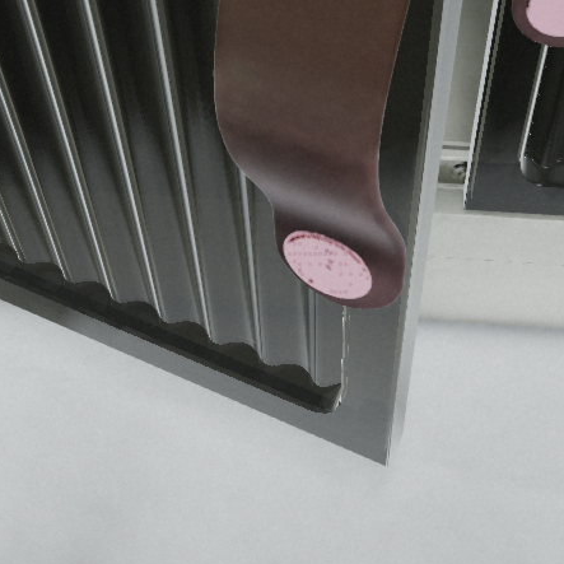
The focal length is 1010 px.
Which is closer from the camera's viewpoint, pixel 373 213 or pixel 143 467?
pixel 373 213

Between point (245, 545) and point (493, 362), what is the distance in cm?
7.9

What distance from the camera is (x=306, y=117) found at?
0.107m

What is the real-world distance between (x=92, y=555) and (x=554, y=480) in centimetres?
11.1

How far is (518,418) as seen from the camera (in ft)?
0.838

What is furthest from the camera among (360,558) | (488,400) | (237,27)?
(488,400)

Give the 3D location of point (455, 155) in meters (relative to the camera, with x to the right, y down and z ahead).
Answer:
(0.040, -0.029, 0.230)

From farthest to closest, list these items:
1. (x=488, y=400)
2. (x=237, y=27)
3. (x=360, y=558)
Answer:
1. (x=488, y=400)
2. (x=360, y=558)
3. (x=237, y=27)

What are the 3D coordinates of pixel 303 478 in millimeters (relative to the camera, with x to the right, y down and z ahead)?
(5, 47, 249)

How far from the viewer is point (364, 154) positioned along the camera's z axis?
10.7 centimetres

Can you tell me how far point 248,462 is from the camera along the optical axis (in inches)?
9.91

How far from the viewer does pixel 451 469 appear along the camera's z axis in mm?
249

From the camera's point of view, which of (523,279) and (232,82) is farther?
(523,279)

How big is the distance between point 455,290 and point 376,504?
0.058m

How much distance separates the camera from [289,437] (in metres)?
0.255

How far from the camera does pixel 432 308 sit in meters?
0.268

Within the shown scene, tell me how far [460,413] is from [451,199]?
0.056m

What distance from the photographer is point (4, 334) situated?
27.5 cm

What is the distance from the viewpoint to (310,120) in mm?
107

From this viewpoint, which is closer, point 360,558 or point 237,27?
point 237,27

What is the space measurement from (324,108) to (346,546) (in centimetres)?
15.6

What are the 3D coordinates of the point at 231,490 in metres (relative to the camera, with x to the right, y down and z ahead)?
(-0.012, 0.050, 0.248)
